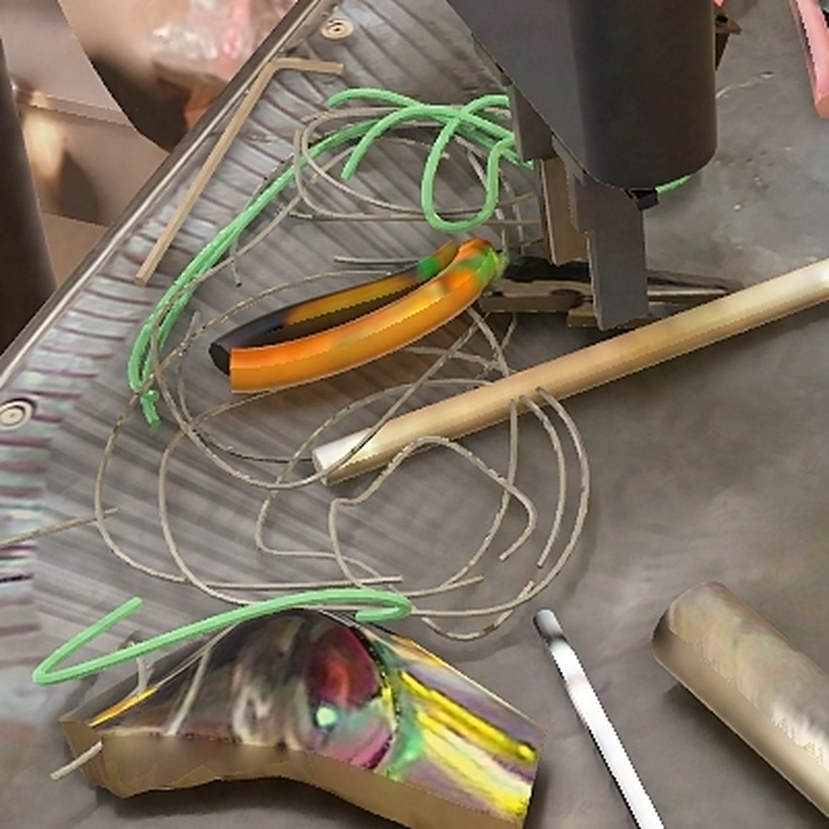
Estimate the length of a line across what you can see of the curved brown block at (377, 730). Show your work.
True span ≈ 15.1 cm
Edges: (117, 684), (539, 759)
Span in the image = √((539 - 117)² + (759 - 684)²) = 429 px
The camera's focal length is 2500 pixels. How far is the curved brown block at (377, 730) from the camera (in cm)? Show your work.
Depth = focal length · true span / span in the image = 2500 · 15.1 / 429 = 88.0 cm
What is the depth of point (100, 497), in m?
0.922
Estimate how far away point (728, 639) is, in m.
0.813
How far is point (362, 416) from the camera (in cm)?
96.6
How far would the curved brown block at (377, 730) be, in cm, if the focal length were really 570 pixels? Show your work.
Depth = focal length · true span / span in the image = 570 · 15.1 / 429 = 20.1 cm
